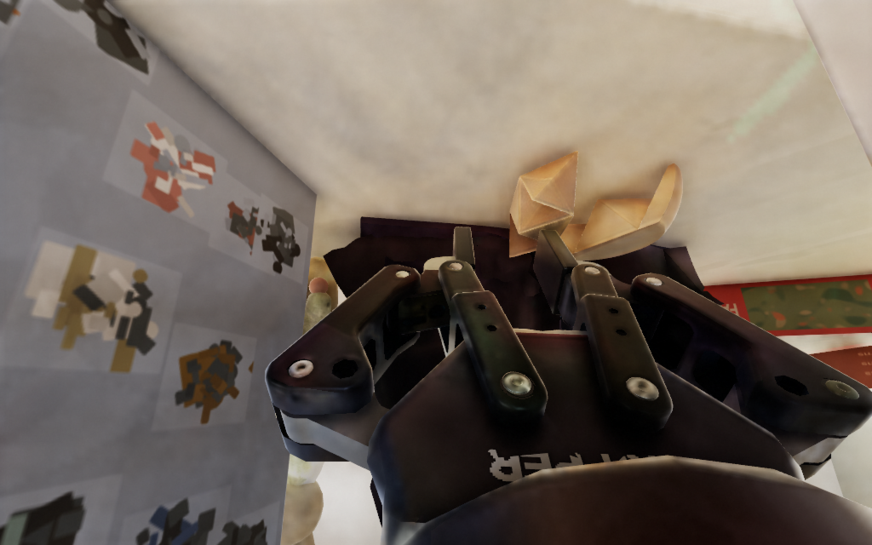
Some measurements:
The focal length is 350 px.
How would the gripper need to translate, in its own coordinates, for its tips to touch pixel (x=863, y=198)?
[A] 0.186 metres to the right, 0.015 metres up and 0.028 metres forward
[B] 0.186 metres to the left, 0.015 metres up and 0.028 metres forward
A
Lateral shift needed to align the end effector with pixel (x=581, y=259)?
[A] 0.047 metres to the left
[B] 0.047 metres to the right
B
Pixel (x=861, y=233) on the left side of the tool?
[A] Yes
[B] No
B
if the hand moves 0.032 metres straight ahead, does it still fall short of pixel (x=581, y=259)
[A] No
[B] Yes
A
Along the approach vector, what's the offset from the TCP to pixel (x=861, y=233)?
[A] 0.029 metres
[B] 0.057 metres
B
Quick one: in the hand's frame, is pixel (x=581, y=259) up or down from the tool line, and how far in metres?
0.017 metres down
